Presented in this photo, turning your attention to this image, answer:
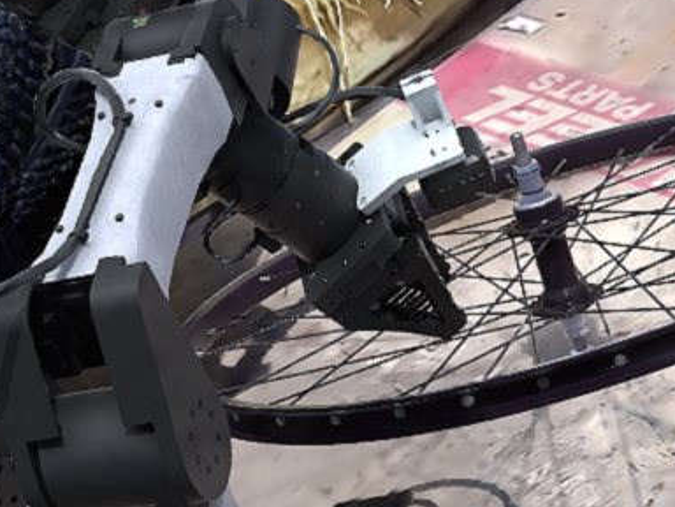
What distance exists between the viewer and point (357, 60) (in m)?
2.435

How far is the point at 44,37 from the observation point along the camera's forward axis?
211.3cm

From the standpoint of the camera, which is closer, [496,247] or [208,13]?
[208,13]

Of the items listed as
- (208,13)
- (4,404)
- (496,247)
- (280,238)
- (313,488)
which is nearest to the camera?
(4,404)

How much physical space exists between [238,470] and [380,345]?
0.159 meters

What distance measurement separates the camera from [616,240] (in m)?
2.098

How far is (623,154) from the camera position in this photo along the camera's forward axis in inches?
86.02

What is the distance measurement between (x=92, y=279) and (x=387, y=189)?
0.274m

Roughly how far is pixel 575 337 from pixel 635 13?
1.768ft

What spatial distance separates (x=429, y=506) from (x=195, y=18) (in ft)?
1.754

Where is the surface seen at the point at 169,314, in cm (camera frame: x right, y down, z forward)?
(-8.2, 3.0, 132.7)

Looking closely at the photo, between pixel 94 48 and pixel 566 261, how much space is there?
37.0 centimetres

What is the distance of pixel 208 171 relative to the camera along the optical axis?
1521mm

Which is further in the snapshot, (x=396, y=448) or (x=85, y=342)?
(x=396, y=448)

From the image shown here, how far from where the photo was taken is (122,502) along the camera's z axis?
1.340 meters

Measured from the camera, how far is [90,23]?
184.4 centimetres

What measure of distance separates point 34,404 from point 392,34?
1.167 m

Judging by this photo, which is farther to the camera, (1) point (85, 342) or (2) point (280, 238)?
(2) point (280, 238)

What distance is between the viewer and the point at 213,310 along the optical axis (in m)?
2.051

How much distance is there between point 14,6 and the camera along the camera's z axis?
1848 millimetres

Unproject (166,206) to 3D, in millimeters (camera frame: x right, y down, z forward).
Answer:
(-88, -24, 1392)

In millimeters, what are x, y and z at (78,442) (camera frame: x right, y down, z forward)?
(-127, 93, 1333)

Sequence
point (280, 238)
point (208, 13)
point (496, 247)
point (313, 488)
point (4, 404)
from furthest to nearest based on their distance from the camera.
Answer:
point (496, 247), point (313, 488), point (280, 238), point (208, 13), point (4, 404)
